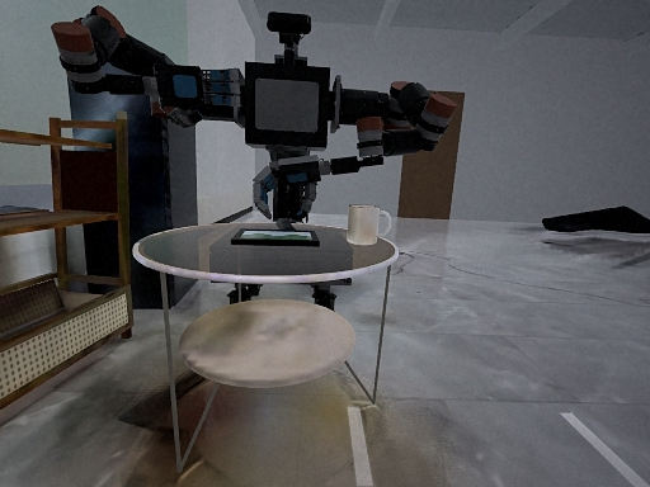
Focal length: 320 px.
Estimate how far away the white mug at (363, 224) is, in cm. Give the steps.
Real size ≈ 10.6 cm
Opposite edges: (347, 224), (390, 224)
Size in pixels = 390 − 347 = 43 px
Distance = focal length × real size ÷ size in pixels = 320 × 10.6 ÷ 43 = 78.9 cm
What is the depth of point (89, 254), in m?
1.367
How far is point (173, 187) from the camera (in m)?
1.380
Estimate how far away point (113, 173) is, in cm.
110.0
